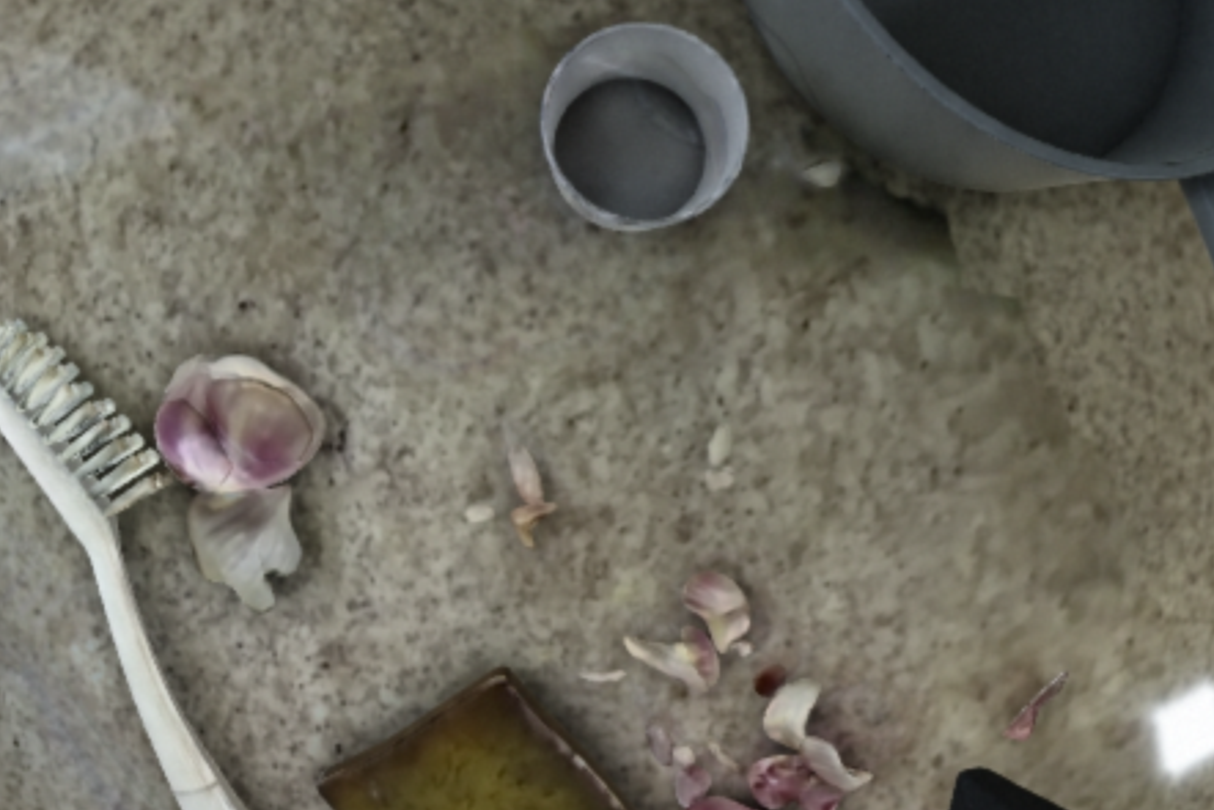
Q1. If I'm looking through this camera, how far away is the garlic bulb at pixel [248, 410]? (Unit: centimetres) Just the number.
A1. 29.6

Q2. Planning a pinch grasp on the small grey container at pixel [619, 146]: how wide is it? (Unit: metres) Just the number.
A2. 0.050

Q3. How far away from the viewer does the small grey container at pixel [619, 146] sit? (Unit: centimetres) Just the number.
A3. 30.2

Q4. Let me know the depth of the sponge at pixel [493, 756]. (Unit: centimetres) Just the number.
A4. 29.2

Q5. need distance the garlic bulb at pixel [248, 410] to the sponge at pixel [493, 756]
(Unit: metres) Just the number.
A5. 0.119

